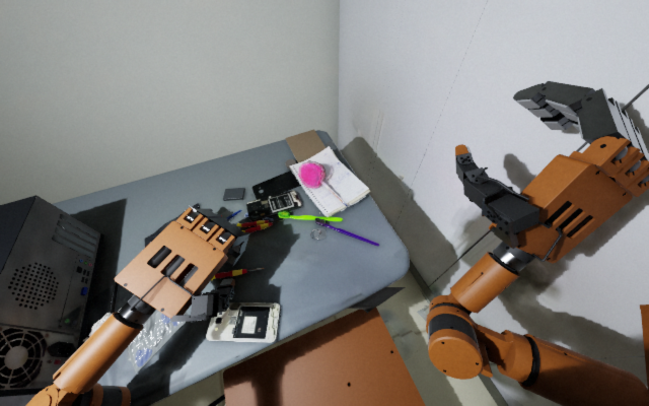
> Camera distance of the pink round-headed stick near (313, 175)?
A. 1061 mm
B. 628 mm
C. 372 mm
B.
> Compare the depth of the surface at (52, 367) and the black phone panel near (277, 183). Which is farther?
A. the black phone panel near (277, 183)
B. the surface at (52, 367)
A.
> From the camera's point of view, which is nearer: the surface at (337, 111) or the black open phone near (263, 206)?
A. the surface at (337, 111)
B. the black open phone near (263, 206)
B.
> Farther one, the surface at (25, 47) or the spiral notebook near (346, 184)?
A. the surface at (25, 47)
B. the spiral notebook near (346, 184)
A.
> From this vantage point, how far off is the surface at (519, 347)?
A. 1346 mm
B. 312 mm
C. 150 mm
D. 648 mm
B.
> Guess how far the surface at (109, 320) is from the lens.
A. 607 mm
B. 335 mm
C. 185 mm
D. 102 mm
B.
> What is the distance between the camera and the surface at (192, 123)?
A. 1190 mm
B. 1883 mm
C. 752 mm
A.
